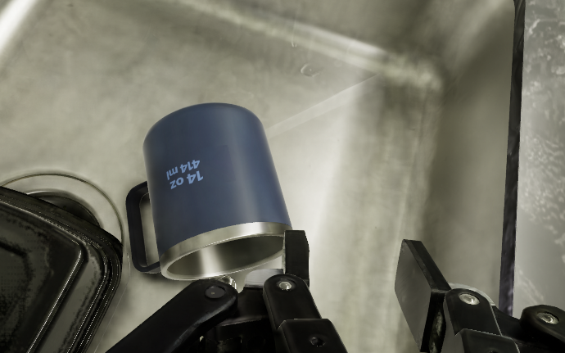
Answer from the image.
Depth-wise, of pixel (237, 74) and the dark blue mug at (234, 205), the nearer is the dark blue mug at (234, 205).
Depth-wise, of pixel (29, 43) and pixel (257, 167), the nearer is pixel (257, 167).
Depth-wise, of pixel (74, 182) and pixel (64, 234), the nearer is pixel (64, 234).
Depth-wise, of pixel (221, 283) and pixel (469, 211), the nearer is pixel (221, 283).
